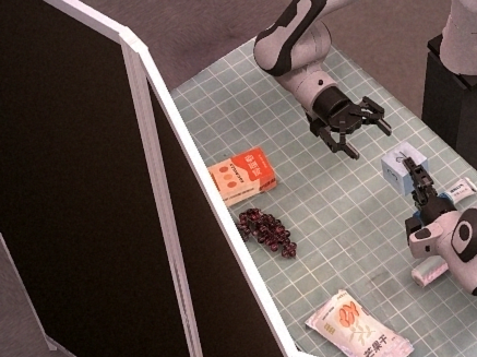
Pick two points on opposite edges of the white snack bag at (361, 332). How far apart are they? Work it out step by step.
Actual size ≈ 9.8 cm
Endpoints: (345, 353), (373, 317)
Size in pixels = √((373 - 345)² + (353 - 317)²) = 46 px
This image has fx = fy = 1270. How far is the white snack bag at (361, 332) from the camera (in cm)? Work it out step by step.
Depth = focal length × actual size / size in pixels = 1270 × 9.8 / 46 = 270.6 cm
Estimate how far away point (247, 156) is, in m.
2.849
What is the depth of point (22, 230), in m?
2.805
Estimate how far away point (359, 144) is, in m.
2.938
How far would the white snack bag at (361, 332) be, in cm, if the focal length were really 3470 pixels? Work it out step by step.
Depth = focal length × actual size / size in pixels = 3470 × 9.8 / 46 = 739.3 cm
